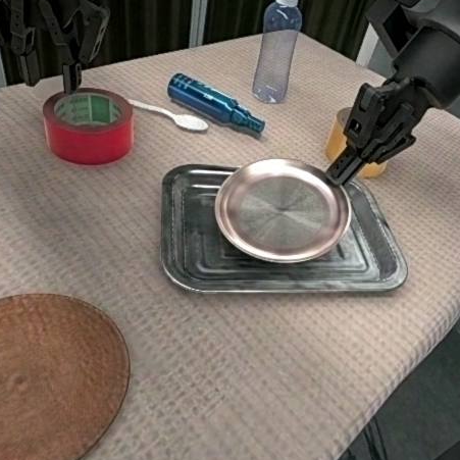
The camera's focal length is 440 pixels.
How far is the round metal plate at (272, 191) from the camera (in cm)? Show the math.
True size: about 14.2 cm
Edge pixels: (214, 210), (351, 210)
Size in pixels = 351 - 214 = 137 px
Depth = focal length * true size / size in pixels = 440 * 14.2 / 137 = 45.6 cm
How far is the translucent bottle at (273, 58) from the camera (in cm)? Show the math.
True size: about 14.4 cm
Edge pixels: (264, 101), (285, 6)
Size in pixels = sqrt((285 - 264)^2 + (101 - 6)^2) = 97 px
Depth = focal length * true size / size in pixels = 440 * 14.4 / 97 = 65.3 cm
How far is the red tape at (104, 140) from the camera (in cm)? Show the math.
True size: about 9.7 cm
Edge pixels: (45, 126), (132, 126)
Size in pixels = 132 - 45 = 87 px
Depth = focal length * true size / size in pixels = 440 * 9.7 / 87 = 49.1 cm
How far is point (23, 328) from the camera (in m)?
0.357
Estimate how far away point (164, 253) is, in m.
0.425
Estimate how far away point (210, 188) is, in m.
0.534
